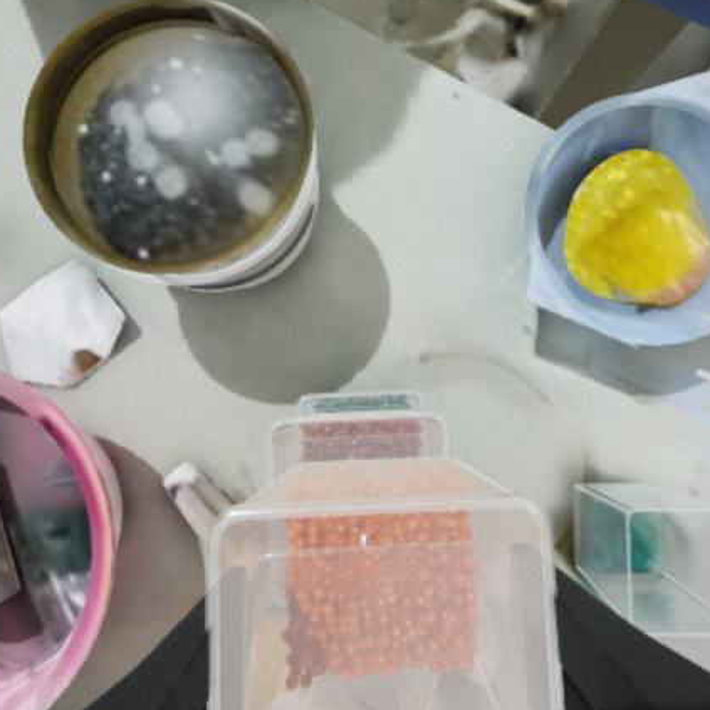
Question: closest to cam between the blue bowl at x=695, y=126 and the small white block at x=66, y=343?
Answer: the blue bowl

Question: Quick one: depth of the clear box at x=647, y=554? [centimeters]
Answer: Maybe 27 cm.

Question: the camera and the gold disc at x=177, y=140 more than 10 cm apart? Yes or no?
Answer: Yes.

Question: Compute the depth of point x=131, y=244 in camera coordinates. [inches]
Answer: Roughly 8 in from the viewpoint.

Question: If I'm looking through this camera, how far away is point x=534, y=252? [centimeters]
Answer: Maybe 25 cm.

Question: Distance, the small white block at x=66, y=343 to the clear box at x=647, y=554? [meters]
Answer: ~0.31 m

